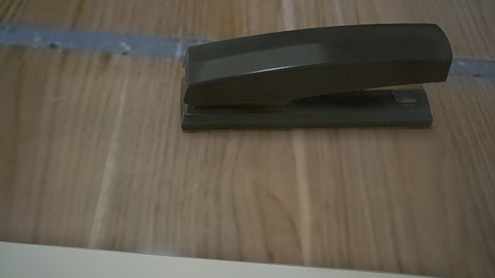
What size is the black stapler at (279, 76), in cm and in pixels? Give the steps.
Actual size ≈ 14.6 cm
Endpoints: (181, 78), (447, 74)
Apparent size = √((447 − 181)² + (78 − 74)²) = 266 px
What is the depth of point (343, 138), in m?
0.27
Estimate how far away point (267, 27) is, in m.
0.32
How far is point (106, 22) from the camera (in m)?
0.31
